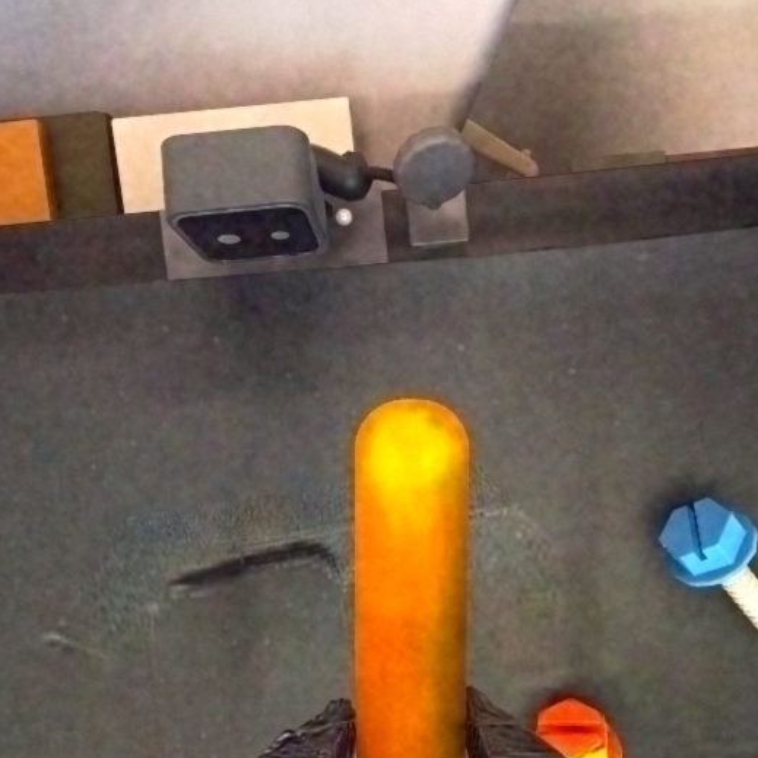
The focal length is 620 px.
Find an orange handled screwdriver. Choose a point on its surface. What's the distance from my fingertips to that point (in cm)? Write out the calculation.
Where the fingertips would meet: at (412, 708), depth ≈ 11.9 cm
Orange handled screwdriver: at (422, 684), depth ≈ 9.9 cm
Forward = object depth - fingertip depth = 9.9 - 11.9 = -2.0 cm
Right of the fingertips ≈ 0.2 cm
Down from the fingertips ≈ -1.3 cm
Distance = sqrt(forward^2 + right^2 + down^2) = sqrt((-2.0)^2 + 0.2^2 + (-1.3)^2) = 2.4 cm
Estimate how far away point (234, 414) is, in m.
0.239
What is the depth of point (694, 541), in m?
0.223
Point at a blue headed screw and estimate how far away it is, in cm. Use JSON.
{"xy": [700, 554], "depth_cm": 22.0}
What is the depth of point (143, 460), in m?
0.240
